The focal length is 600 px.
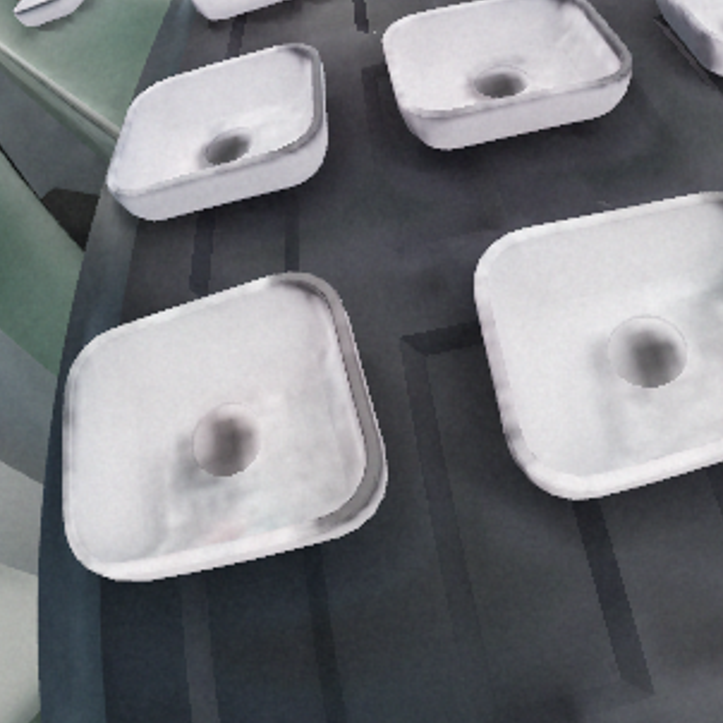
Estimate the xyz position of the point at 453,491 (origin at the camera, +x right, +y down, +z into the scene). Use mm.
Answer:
(11, 17, 74)

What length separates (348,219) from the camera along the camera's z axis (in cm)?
9.7

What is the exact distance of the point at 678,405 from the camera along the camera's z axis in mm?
67

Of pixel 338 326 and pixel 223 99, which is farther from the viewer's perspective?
pixel 223 99

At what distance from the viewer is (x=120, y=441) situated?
83 mm

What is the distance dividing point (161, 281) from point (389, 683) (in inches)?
2.86

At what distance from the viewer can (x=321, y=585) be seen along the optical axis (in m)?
0.07

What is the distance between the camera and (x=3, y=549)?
132mm

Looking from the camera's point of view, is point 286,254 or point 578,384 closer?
point 578,384

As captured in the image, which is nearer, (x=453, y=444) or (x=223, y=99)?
(x=453, y=444)

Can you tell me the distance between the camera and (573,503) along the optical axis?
0.07 meters

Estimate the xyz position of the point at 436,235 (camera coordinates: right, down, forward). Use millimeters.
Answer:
(12, -20, 93)

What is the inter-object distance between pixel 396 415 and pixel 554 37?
0.09 metres

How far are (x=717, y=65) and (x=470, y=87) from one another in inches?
1.94

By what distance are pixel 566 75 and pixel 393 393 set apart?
71 mm

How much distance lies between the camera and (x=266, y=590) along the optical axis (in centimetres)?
7.4

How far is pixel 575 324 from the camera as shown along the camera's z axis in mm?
76
